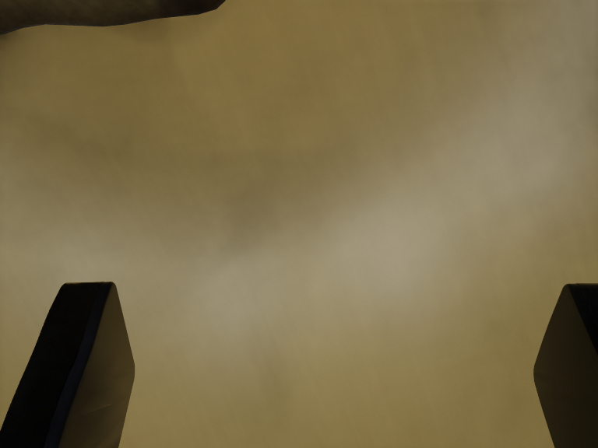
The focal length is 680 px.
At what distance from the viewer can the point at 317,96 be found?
0.233m

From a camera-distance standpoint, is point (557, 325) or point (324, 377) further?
point (324, 377)

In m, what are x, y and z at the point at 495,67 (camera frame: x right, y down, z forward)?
(0.065, -0.052, 0.226)

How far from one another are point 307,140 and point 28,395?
0.170m

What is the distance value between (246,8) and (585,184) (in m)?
0.130

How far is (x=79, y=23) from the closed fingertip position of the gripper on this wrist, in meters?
0.090

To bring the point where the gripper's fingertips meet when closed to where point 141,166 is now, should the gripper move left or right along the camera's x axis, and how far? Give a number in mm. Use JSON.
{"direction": "left", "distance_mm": 62}

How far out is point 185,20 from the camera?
9.01 inches

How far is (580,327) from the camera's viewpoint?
0.290ft

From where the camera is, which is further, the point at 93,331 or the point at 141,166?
the point at 141,166

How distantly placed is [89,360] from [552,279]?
20.1 cm

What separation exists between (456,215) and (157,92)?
11.3 cm

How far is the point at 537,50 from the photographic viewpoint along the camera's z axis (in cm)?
22.4

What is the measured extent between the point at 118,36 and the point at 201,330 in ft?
0.366

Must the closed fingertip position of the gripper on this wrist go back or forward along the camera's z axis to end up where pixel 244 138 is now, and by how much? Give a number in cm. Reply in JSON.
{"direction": "forward", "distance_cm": 13.4}

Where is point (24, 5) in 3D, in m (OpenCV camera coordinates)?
(-0.058, -0.046, 0.143)

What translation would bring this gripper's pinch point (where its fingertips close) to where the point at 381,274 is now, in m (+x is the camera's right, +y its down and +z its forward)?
(0.025, 0.008, 0.145)

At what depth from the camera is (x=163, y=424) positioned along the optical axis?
276mm

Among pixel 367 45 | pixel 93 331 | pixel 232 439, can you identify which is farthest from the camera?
pixel 232 439

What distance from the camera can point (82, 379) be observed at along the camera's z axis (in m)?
0.081

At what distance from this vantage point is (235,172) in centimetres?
24.3

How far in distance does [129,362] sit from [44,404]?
0.025 m

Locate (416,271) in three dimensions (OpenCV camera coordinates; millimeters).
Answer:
(43, 17, 249)

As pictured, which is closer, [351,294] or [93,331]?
[93,331]

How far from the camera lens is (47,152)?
246mm

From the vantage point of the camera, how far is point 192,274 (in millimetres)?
256

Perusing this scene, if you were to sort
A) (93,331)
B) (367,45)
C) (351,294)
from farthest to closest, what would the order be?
1. (351,294)
2. (367,45)
3. (93,331)
